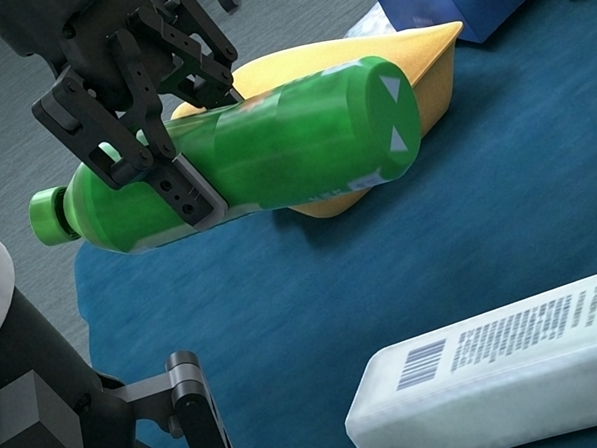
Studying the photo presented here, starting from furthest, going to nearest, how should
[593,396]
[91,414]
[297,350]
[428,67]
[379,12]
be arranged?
[379,12]
[428,67]
[297,350]
[593,396]
[91,414]

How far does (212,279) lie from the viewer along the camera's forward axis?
1339 mm

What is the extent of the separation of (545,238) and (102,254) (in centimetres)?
43.4

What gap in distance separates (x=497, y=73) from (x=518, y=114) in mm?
69

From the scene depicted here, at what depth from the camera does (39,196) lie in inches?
45.69

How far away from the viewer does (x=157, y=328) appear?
52.31 inches

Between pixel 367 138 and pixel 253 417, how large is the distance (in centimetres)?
19.7

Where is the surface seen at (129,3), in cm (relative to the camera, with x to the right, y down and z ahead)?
(-8.5, -11.1, 111.1)

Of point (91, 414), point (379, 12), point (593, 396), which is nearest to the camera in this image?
point (91, 414)

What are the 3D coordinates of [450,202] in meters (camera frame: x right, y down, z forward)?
(0.085, -0.012, 1.229)

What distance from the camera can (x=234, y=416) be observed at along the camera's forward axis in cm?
117.9

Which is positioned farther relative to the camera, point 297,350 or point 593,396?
point 297,350

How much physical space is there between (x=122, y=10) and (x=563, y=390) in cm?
31.1

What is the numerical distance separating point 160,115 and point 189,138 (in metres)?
0.024

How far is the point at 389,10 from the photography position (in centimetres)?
143.2

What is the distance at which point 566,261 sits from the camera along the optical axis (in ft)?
3.604

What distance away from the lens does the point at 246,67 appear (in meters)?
1.318

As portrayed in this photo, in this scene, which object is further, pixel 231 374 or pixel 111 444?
pixel 231 374

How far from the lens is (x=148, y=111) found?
1071 millimetres

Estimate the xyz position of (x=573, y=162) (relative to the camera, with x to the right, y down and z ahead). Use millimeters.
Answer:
(148, -33, 1179)

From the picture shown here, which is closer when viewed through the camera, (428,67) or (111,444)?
(111,444)

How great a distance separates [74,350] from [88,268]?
2.345 feet

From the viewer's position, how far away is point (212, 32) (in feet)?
3.760
